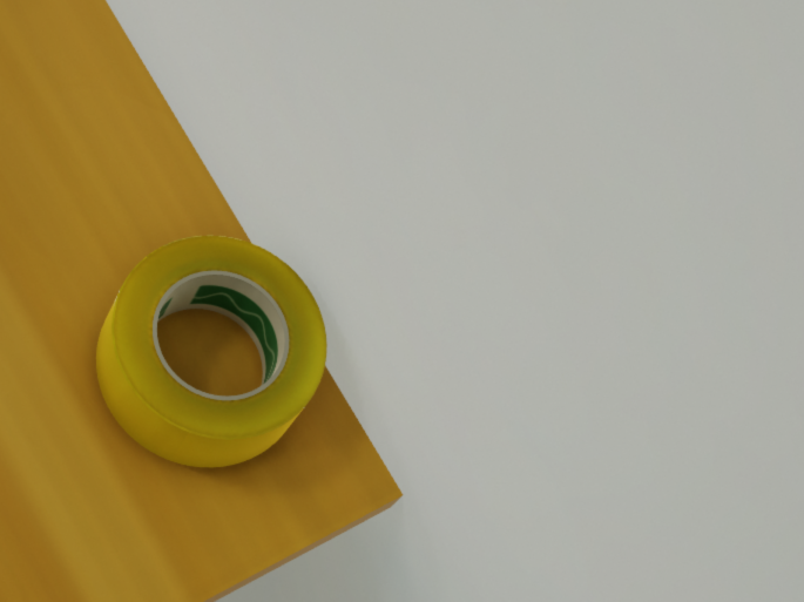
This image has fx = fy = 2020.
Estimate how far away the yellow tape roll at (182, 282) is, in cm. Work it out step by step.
Real size: about 13.9 cm
Edge pixels: (159, 456), (263, 248)
Size in the image = sqrt((263 - 159)^2 + (456 - 248)^2) = 233 px
Distance from the camera = focal length * real size / size in the image = 2020 * 13.9 / 233 = 120.5 cm
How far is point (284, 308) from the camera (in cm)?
120.7
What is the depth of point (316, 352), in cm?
120.2
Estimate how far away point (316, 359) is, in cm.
120.0
